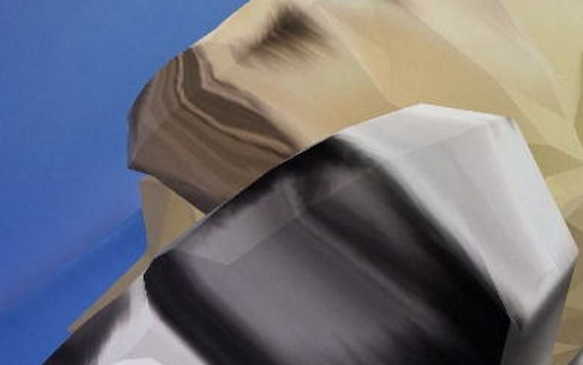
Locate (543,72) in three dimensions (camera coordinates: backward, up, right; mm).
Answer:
(-481, 19, 43)

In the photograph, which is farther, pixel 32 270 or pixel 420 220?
pixel 32 270

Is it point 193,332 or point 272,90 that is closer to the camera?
point 193,332

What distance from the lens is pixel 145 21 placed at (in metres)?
0.580

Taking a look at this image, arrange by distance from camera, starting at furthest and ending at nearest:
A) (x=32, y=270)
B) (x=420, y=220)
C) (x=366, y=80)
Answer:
(x=32, y=270) → (x=366, y=80) → (x=420, y=220)

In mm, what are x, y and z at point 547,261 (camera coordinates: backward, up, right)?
(-445, -13, 41)

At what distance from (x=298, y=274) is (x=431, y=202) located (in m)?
0.023

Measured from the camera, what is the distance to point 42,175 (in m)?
0.587

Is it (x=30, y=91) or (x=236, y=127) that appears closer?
(x=236, y=127)

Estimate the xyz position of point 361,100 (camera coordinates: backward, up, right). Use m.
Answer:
(-0.482, 0.014, 0.012)

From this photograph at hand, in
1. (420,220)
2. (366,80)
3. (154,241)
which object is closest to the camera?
(420,220)

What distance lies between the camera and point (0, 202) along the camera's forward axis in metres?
0.580

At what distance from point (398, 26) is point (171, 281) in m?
0.067

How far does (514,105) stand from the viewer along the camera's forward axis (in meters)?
0.480

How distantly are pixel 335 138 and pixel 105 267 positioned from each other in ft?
0.672

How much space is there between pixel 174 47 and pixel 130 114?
0.250ft

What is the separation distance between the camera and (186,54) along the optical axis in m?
0.494

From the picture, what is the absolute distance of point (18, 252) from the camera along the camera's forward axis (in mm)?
600

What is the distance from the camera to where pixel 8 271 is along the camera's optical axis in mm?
601

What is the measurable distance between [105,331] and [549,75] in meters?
0.089

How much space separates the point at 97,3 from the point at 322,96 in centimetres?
9.1

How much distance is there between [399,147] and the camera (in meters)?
0.421

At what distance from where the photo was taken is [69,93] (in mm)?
574
